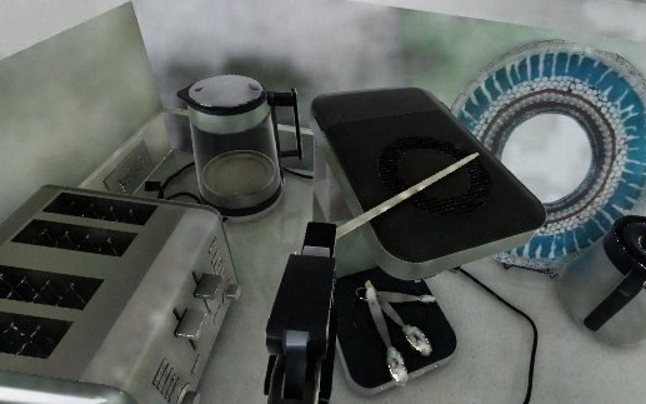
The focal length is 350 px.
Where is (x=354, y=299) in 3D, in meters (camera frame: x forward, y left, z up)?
(0.591, -0.056, -0.154)

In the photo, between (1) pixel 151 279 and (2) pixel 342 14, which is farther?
(2) pixel 342 14

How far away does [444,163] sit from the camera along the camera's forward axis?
0.355m

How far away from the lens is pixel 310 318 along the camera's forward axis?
0.546 ft

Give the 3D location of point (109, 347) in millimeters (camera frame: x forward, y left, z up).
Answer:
(381, 201, -135)

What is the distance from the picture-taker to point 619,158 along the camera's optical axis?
2.001 ft

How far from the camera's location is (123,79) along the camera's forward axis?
0.697 metres

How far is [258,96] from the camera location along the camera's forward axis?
23.71 inches

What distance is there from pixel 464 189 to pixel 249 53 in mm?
543

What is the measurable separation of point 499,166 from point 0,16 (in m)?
0.383

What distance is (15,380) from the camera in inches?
14.30

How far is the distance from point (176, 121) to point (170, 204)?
1.282ft

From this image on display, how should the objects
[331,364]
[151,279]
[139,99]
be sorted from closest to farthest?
[331,364], [151,279], [139,99]

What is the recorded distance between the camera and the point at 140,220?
53.7 centimetres

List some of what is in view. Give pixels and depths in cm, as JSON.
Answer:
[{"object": "silver toaster", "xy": [38, 309], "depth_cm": 40.7}, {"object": "silver thermal jug", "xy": [639, 302], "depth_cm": 50.3}, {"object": "glass electric kettle", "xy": [221, 108], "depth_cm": 57.8}, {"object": "wooden stick", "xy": [356, 222], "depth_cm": 29.0}]

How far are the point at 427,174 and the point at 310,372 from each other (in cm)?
22.6

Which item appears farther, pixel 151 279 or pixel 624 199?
pixel 624 199

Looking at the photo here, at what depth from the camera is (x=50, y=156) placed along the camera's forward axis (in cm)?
59.0
